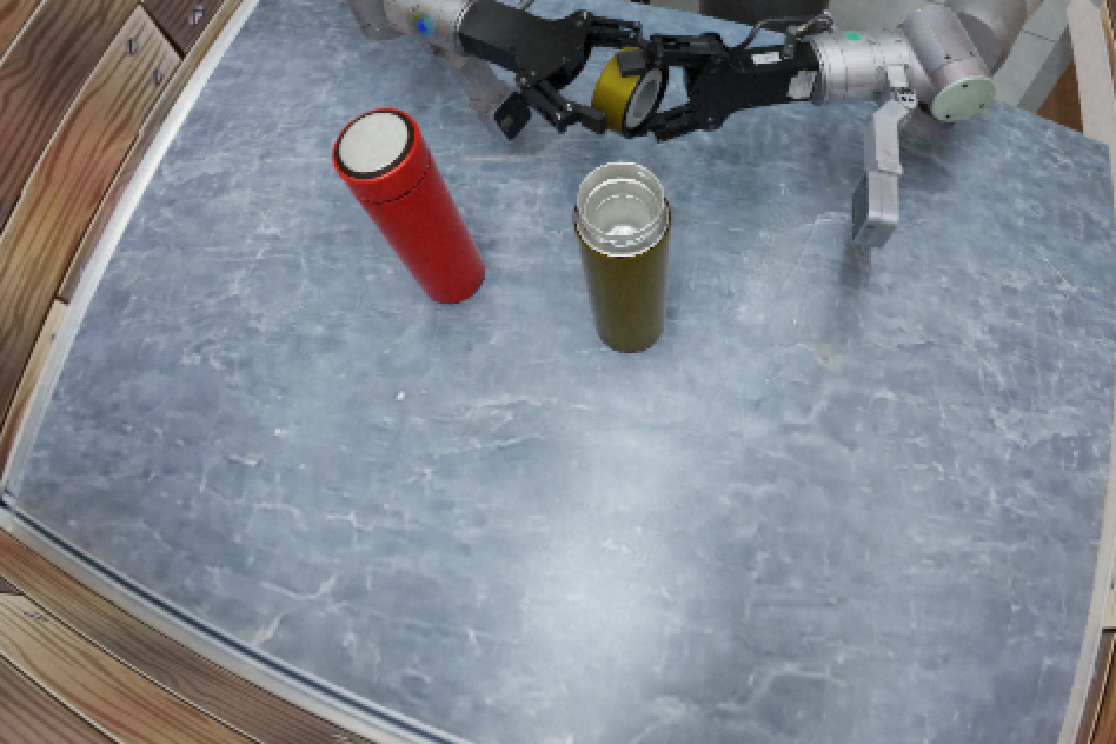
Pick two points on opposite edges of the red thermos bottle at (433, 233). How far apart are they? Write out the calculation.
Physical size ≈ 6.4 cm
Edges: (398, 255), (463, 216)
Size in pixels = √((463 − 398)² + (255 − 216)²) = 76 px
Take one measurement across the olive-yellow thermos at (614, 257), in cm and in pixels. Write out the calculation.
Physical size ≈ 6.1 cm
Edges: (579, 257), (668, 257)
Size in pixels = 668 − 579 = 89 px
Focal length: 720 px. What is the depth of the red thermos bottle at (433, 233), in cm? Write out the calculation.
Distance from the camera = focal length × physical size / size in pixels = 720 × 6.4 / 76 = 60.6 cm
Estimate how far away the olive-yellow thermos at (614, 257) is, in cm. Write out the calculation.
Distance from the camera = focal length × physical size / size in pixels = 720 × 6.1 / 89 = 49.3 cm
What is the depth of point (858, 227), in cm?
44.5
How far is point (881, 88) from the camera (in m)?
0.466
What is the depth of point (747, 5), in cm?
73.2
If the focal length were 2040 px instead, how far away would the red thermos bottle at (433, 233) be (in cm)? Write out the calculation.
Distance from the camera = focal length × physical size / size in pixels = 2040 × 6.4 / 76 = 171.8 cm
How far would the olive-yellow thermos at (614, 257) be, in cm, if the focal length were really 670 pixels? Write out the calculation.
Distance from the camera = focal length × physical size / size in pixels = 670 × 6.1 / 89 = 45.9 cm
